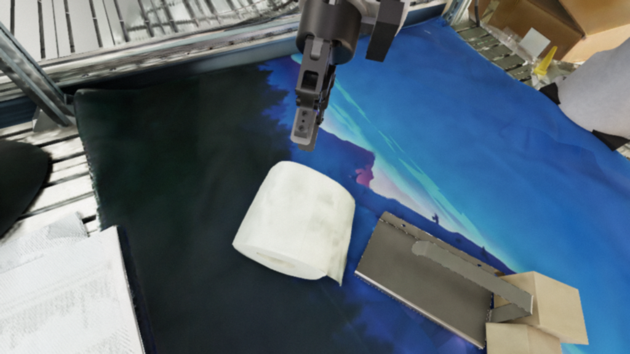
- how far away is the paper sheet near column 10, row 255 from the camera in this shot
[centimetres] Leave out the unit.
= 33.9
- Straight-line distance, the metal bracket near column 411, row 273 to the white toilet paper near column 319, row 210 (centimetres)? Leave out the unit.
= 16.1
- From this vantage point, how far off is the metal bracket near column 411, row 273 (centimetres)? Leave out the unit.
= 36.5
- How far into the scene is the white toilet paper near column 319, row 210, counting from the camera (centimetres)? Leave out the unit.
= 31.6
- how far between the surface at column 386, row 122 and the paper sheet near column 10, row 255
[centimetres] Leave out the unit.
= 57.3
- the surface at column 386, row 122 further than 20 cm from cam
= Yes.
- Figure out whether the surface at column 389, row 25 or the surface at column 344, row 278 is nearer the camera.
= surface at column 389, row 25
